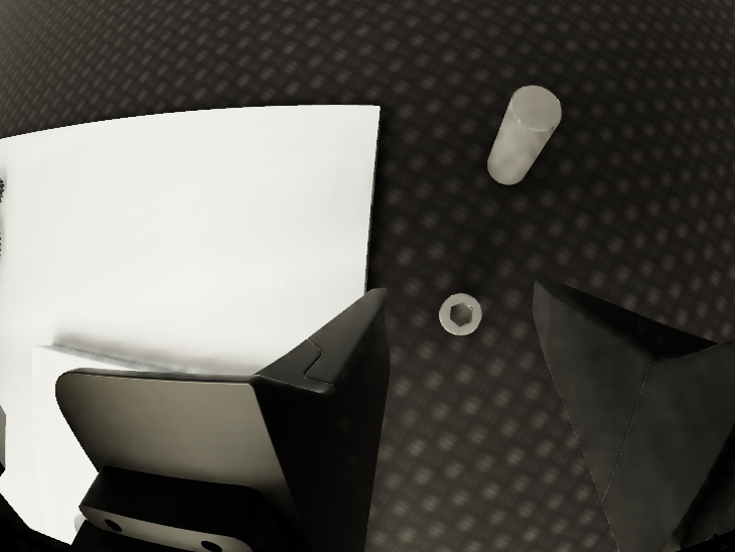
Question: Ignore everything else; how wide is the grey peg seen at (x=526, y=140)? Answer in millimetres.
Answer: Approximately 15 mm.

